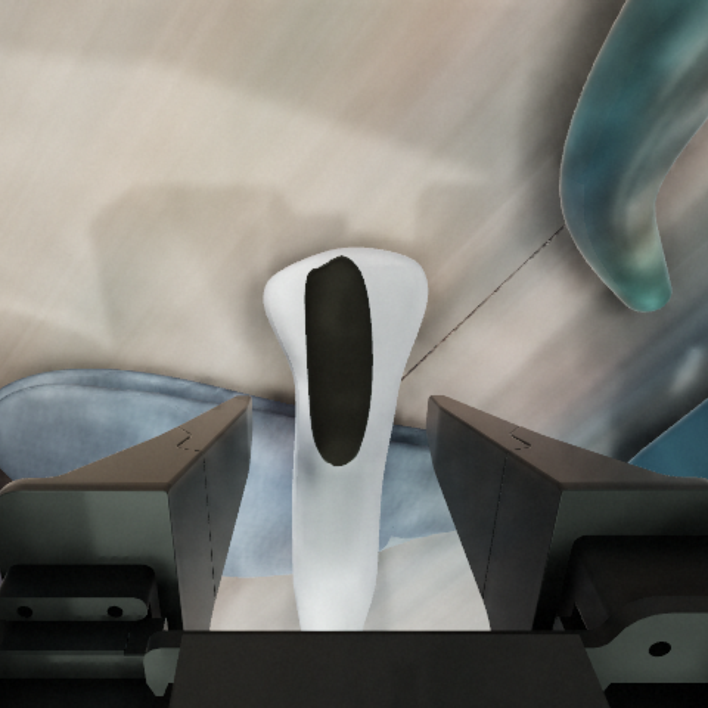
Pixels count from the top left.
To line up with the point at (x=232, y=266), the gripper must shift left.
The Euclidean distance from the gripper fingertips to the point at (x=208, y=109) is 0.079 meters.
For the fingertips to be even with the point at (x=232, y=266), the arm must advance 0.012 meters.
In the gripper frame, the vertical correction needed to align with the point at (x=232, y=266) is 0.034 meters up.
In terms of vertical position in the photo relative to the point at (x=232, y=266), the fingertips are further down.
